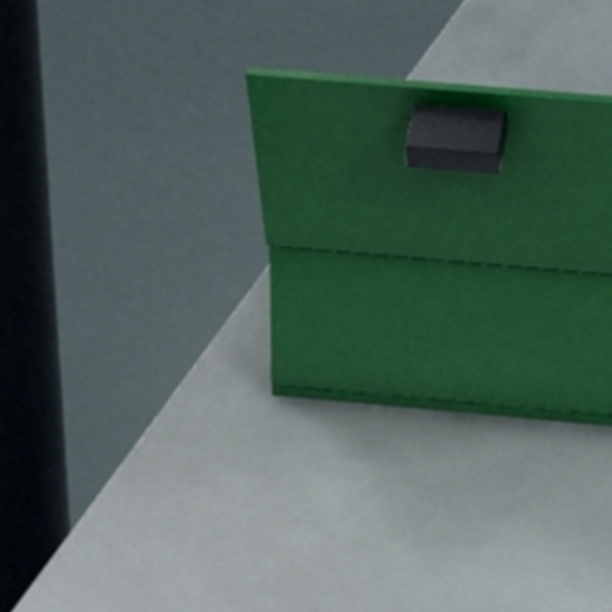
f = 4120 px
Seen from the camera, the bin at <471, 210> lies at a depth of 5.3 ft.
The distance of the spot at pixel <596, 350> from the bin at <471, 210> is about 0.3 ft.
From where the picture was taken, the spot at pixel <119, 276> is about 10.9 ft away.
